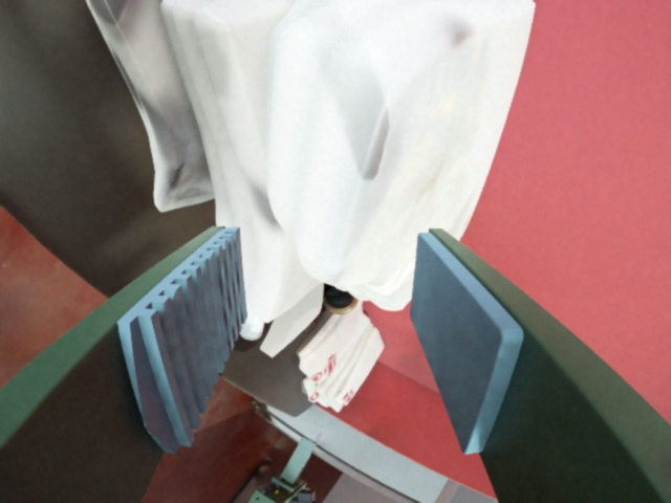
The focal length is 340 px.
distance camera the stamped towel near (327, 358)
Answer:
Roughly 109.7 centimeters.
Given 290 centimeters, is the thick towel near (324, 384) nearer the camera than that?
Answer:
Yes
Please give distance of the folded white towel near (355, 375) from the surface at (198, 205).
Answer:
Around 104.6 centimeters, point to point.
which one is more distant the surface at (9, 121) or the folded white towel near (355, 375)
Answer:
The folded white towel near (355, 375) is farther.
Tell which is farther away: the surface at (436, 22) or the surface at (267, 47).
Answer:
The surface at (267, 47) is further.
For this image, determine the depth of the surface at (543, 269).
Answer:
Maybe 60.3 centimeters.
